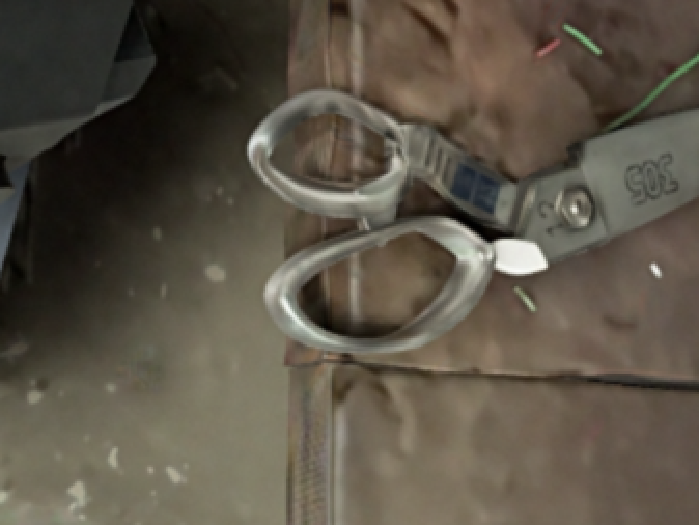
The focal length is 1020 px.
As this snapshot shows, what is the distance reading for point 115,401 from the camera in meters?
1.212

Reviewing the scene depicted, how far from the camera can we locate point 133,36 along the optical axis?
0.207 meters

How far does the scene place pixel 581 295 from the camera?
0.426 metres

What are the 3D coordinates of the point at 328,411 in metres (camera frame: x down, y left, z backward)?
(0.053, 0.008, -0.358)

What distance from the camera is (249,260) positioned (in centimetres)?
132.7

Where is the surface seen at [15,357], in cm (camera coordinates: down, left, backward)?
(11.2, 39.2, -116.6)

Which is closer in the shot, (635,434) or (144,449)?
(635,434)

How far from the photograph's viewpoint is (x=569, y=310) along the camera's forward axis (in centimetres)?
42.1

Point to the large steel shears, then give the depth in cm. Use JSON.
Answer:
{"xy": [577, 204], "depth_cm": 40.8}

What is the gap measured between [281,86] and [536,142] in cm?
99.4

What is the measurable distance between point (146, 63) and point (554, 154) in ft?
0.834

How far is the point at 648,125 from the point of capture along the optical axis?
44.5 centimetres

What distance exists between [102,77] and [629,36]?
31.9cm

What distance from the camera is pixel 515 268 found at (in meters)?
0.395

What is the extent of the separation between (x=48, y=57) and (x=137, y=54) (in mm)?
29

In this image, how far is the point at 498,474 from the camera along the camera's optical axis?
387mm
